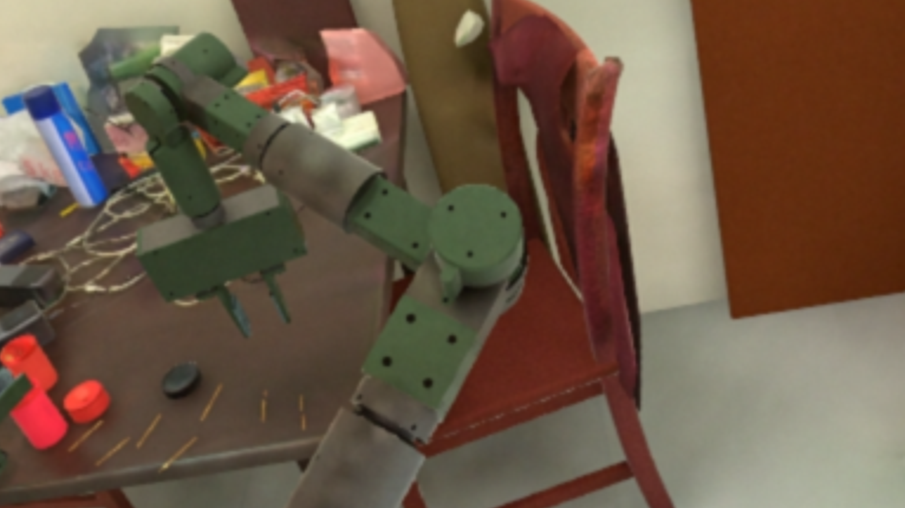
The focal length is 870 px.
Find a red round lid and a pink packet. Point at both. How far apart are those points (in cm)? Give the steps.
Red round lid: at (86, 393), depth: about 110.6 cm
Pink packet: at (376, 60), depth: about 157.3 cm
Offset across the image: about 62.9 cm
Depth offset = 157.3 - 110.6 = 46.7 cm
Total distance = sqrt(offset across the image^2 + depth offset^2) = sqrt(62.9^2 + 46.7^2) = 78.3 cm
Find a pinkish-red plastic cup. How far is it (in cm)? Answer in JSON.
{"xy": [31, 417], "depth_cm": 105.1}
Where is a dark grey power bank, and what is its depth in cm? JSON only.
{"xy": [34, 287], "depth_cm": 132.4}
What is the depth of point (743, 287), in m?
1.883
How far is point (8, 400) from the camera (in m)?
1.016
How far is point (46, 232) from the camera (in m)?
1.576
